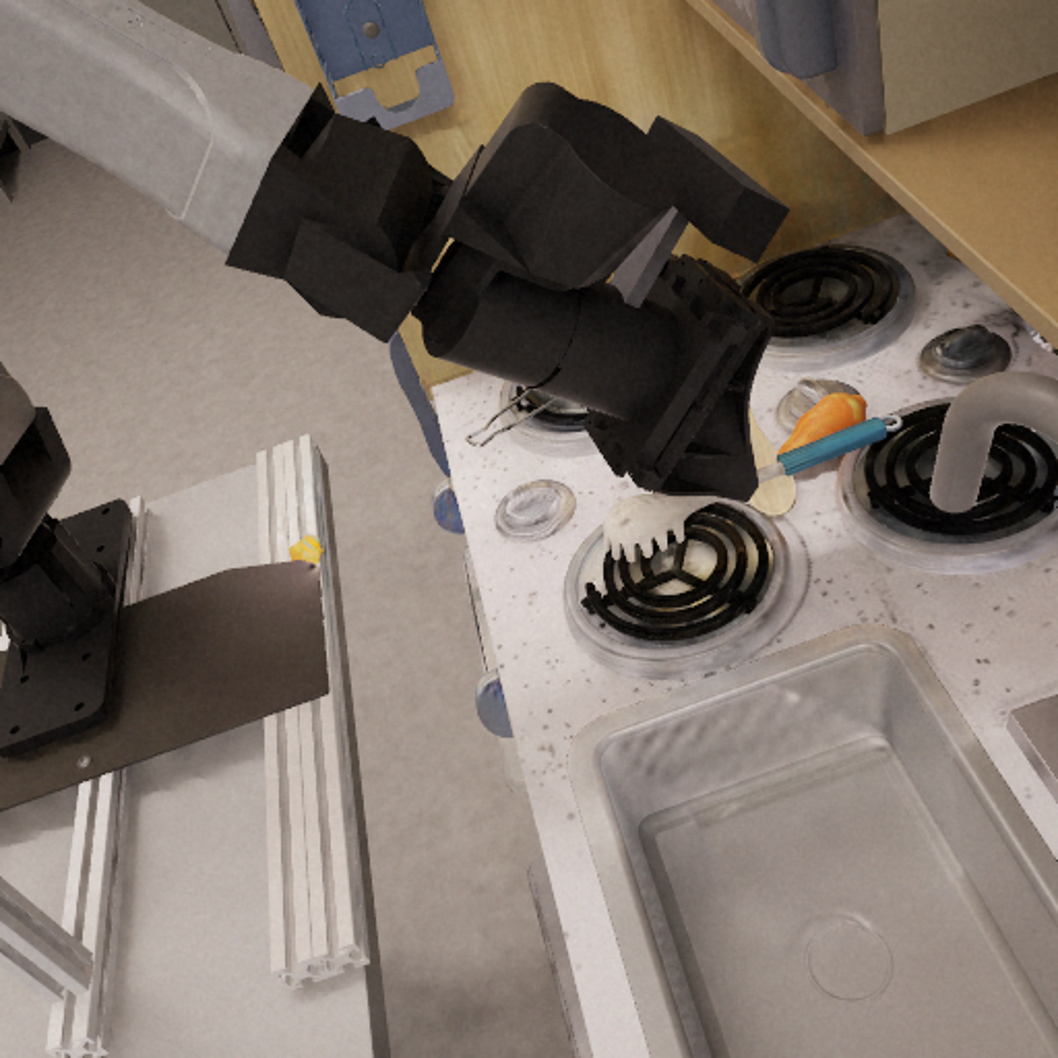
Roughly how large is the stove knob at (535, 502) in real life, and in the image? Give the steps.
True size ≈ 3.5 cm
Opposite edges: (504, 513), (557, 495)
Size in the image = sqrt((557 - 504)^2 + (513 - 495)^2) = 56 px
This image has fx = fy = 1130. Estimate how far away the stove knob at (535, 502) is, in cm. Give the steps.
Distance = focal length * true size / size in the image = 1130 * 3.5 / 56 = 70.6 cm
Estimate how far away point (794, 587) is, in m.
0.614
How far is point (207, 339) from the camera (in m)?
2.309
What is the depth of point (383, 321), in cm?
46.1
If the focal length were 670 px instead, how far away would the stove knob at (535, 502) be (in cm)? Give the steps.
Distance = focal length * true size / size in the image = 670 * 3.5 / 56 = 41.9 cm
